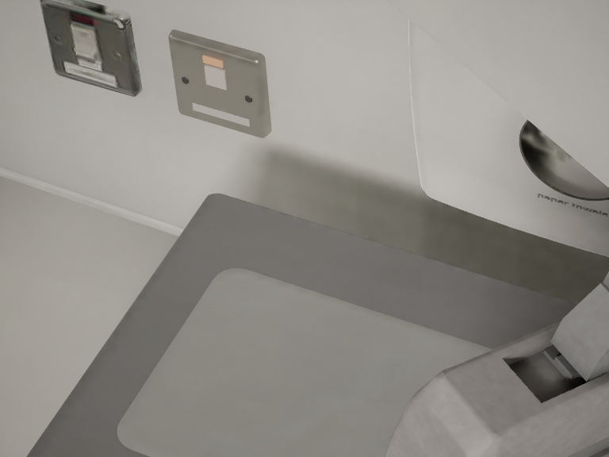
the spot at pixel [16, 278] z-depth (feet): 4.8
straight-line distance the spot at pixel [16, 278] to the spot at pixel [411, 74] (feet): 1.8
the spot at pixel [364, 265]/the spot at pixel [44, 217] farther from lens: spot at pixel [44, 217]
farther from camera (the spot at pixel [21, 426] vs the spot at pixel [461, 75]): spot at pixel [21, 426]
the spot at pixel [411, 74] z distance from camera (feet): 3.4
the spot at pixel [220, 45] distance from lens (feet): 4.2
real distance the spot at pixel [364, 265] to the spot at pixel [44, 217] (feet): 1.6
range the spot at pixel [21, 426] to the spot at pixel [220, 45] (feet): 1.2
